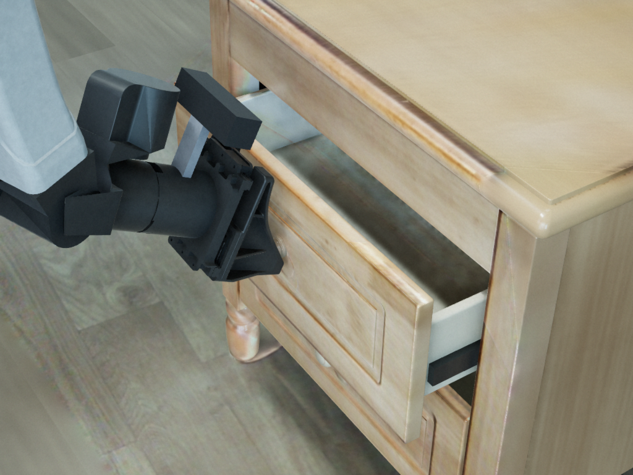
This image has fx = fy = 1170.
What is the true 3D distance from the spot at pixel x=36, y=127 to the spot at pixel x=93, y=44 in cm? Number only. 130.8
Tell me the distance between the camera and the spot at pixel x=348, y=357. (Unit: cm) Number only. 100.2
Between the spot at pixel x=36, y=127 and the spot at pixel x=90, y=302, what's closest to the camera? spot at pixel x=36, y=127
